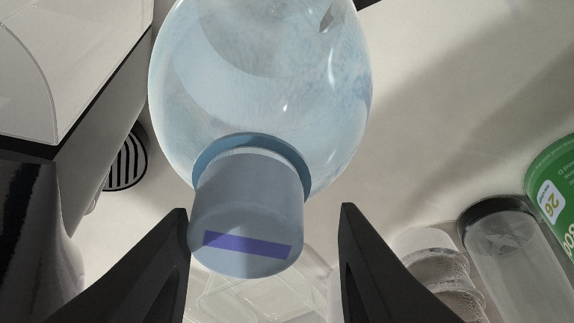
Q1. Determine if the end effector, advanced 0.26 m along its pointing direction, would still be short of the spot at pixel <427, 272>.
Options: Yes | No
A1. No

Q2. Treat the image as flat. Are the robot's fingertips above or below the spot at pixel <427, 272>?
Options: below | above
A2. above

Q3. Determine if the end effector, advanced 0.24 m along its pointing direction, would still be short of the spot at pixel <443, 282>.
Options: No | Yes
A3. No

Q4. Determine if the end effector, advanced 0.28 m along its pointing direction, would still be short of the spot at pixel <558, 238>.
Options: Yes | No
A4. No

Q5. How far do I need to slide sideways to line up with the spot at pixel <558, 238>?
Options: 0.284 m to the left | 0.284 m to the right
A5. 0.284 m to the right

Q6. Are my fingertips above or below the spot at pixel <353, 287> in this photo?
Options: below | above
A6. above

